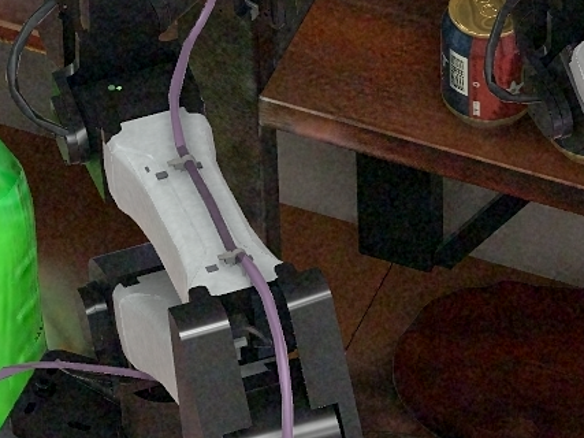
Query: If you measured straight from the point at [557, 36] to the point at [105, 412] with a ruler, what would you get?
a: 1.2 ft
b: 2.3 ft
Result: a
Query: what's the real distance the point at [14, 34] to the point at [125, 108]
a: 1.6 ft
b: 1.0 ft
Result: a
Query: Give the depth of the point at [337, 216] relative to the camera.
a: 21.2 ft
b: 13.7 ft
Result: b
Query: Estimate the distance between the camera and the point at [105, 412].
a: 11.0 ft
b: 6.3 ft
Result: a
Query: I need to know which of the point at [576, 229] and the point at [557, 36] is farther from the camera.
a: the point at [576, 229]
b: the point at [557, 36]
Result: a
